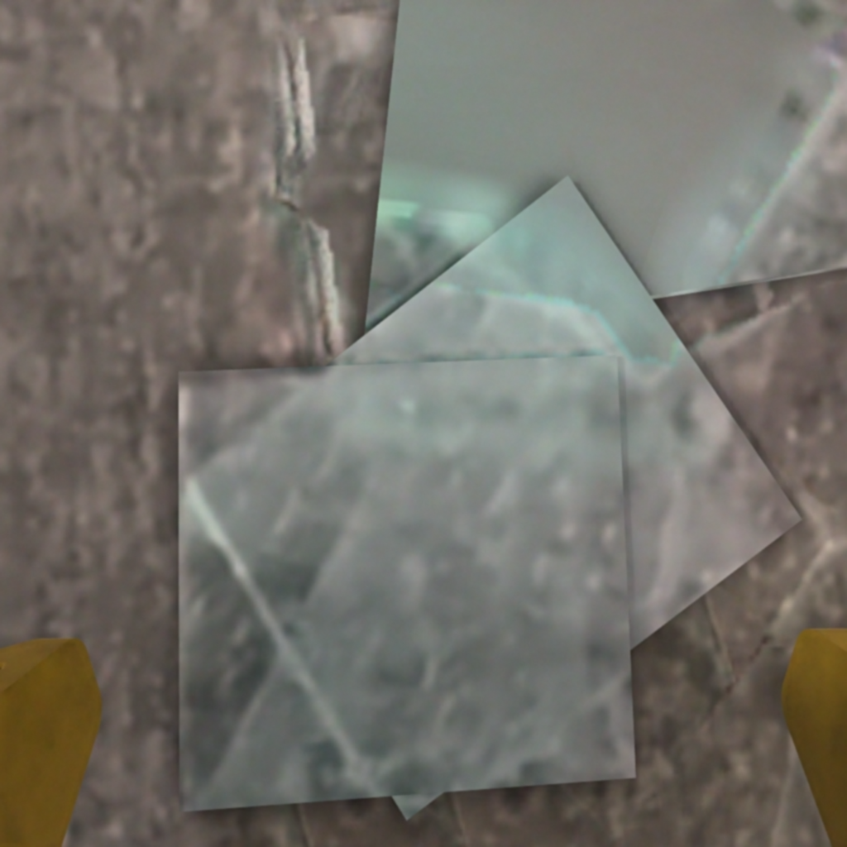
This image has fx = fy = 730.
### What is the two-direction offset between the gripper axis and the spot at [751, 105]?
right by 56 mm, up by 60 mm

### What is the two-direction offset between the gripper axis and the spot at [354, 741]?
left by 13 mm, down by 27 mm

### What is the two-direction offset between the gripper axis and the spot at [335, 782]?
left by 16 mm, down by 33 mm

### find the forward offset of the spot at [335, 782] from the fingertips along the approach axis
~7 mm

### Tell me whether the jaws would still fall short of the spot at [751, 105] once pushed 30 mm along their axis.
yes

### how far till the fingertips are even with the spot at [354, 741]
~10 mm

